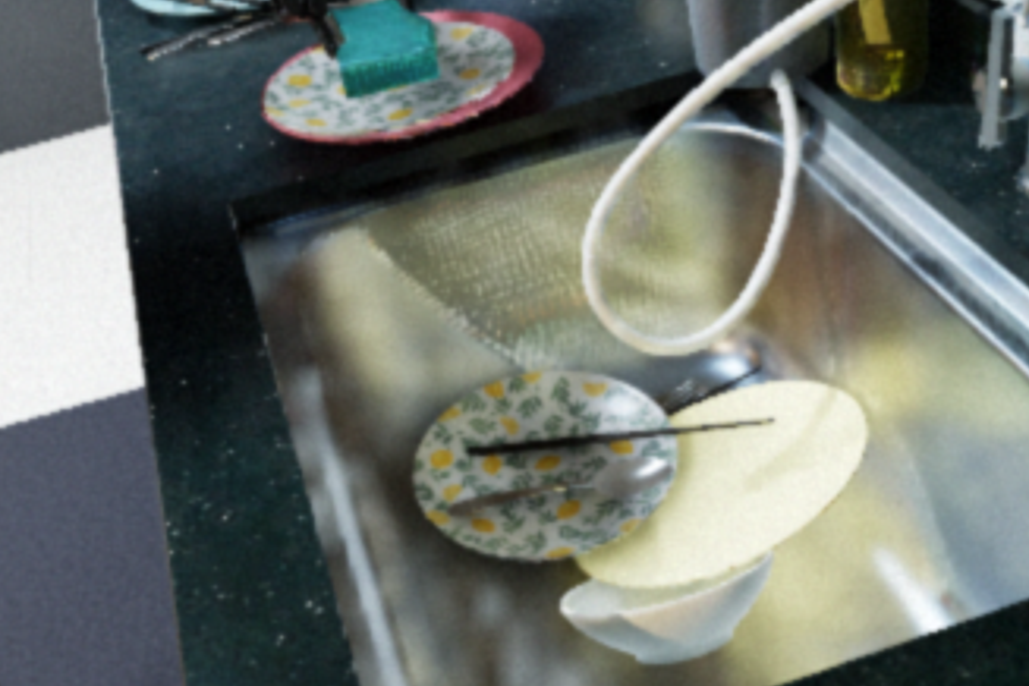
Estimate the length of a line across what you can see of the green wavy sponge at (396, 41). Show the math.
True span: about 7.3 cm
Edges: (337, 56), (433, 33)
Apparent span = sqrt((433 - 337)^2 + (56 - 33)^2) = 99 px
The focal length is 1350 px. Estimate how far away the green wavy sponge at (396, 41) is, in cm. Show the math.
Depth = focal length * true span / apparent span = 1350 * 7.3 / 99 = 99.5 cm
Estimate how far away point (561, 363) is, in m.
1.109
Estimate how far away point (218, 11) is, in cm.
121.8
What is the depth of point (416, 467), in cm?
103.6
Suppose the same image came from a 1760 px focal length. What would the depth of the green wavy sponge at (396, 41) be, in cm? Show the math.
Depth = focal length * true span / apparent span = 1760 * 7.3 / 99 = 129.8 cm
